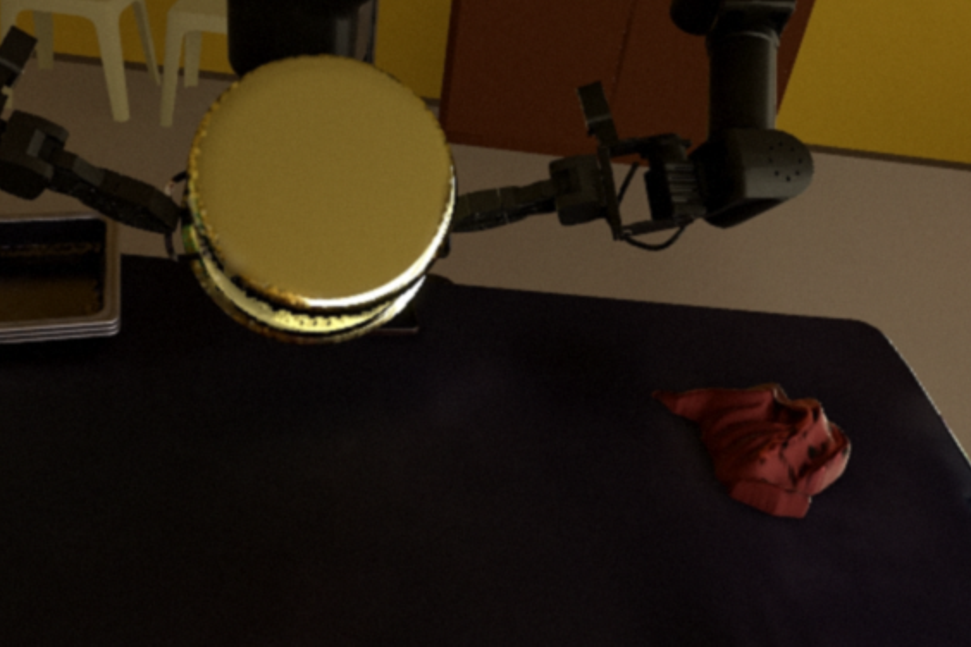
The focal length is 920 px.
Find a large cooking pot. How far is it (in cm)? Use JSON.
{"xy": [303, 246], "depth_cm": 81.9}
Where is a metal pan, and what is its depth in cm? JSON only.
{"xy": [21, 286], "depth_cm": 115.6}
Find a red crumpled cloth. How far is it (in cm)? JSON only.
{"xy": [766, 472], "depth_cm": 100.7}
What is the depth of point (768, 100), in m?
1.02
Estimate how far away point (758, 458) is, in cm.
100.7
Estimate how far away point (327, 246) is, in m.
0.82
